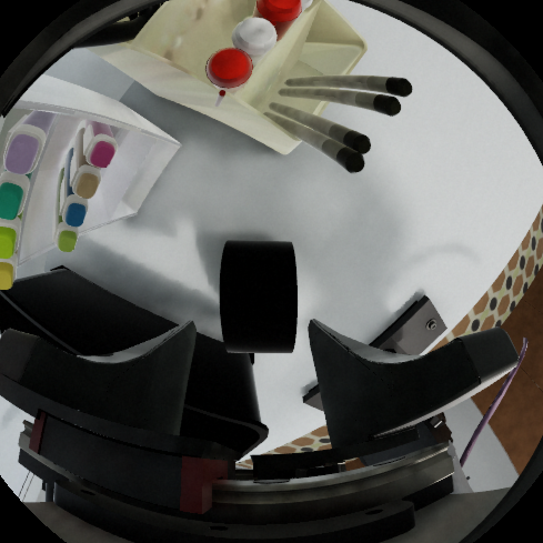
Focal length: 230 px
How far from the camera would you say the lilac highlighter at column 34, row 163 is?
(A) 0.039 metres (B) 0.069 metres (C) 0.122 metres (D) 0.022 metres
A
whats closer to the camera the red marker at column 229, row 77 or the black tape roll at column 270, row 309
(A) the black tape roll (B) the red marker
B
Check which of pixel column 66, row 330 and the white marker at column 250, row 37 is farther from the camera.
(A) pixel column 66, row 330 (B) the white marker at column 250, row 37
A
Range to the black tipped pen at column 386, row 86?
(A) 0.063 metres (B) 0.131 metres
A
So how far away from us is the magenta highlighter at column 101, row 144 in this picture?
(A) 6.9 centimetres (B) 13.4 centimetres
A
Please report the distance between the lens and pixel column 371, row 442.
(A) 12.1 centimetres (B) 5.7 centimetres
B
